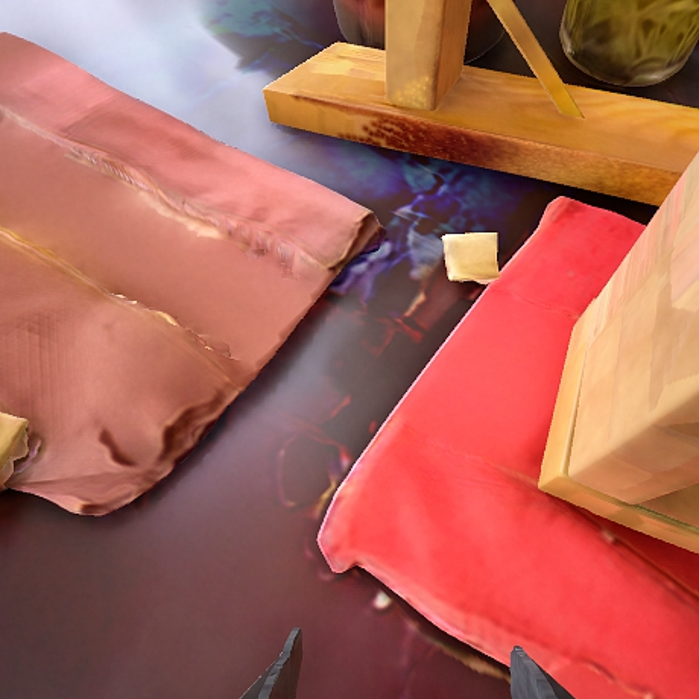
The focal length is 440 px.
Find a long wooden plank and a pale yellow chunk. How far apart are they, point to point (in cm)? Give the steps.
Long wooden plank: at (423, 119), depth: about 18.2 cm
Pale yellow chunk: at (467, 256), depth: about 16.2 cm
Offset in the image plane: about 6.4 cm
Depth offset = 18.2 - 16.2 = 2.0 cm
Distance = sqrt(offset in the image plane^2 + depth offset^2) = sqrt(6.4^2 + 2.0^2) = 6.7 cm
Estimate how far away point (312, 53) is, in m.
0.231
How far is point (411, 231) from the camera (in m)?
0.177
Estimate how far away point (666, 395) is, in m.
0.072
